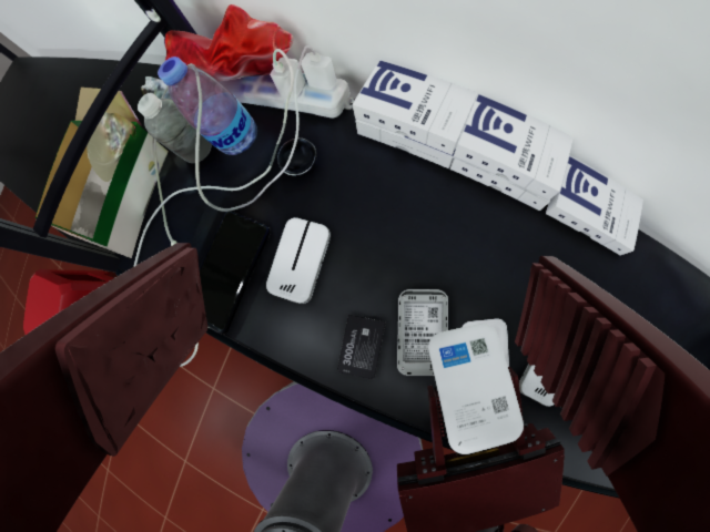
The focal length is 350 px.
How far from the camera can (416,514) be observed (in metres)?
0.274

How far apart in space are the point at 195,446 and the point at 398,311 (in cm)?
132.3

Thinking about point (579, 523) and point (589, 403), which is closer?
point (589, 403)

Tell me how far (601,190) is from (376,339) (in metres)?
0.375

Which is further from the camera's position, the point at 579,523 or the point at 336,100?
the point at 579,523

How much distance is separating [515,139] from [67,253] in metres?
0.625

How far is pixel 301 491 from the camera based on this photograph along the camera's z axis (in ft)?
2.079

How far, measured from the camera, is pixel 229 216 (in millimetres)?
481

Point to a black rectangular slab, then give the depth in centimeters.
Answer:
(222, 295), 46.5 centimeters

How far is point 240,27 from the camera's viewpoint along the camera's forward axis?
40.0 centimetres

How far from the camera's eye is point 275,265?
0.455 meters

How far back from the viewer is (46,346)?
0.032 meters

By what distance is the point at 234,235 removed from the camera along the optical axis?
0.476 m

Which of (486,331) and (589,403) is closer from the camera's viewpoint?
(589,403)

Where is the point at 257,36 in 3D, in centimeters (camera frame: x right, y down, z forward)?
(-13.3, -31.4, 39.9)

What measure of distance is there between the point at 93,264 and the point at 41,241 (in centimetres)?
11.5

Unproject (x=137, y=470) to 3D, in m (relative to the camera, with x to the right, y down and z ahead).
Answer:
(-1.053, 0.989, 1.279)

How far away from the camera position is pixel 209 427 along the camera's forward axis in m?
1.277
